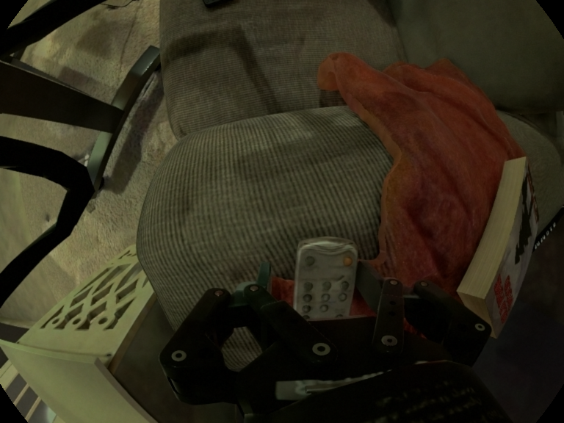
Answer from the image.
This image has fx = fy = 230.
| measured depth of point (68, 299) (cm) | 26.4 |
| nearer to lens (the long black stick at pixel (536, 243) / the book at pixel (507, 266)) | book |
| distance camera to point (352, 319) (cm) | 9.1 |
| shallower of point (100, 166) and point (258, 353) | point (258, 353) |
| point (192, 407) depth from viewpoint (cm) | 23.5 |
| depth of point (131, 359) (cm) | 16.9 |
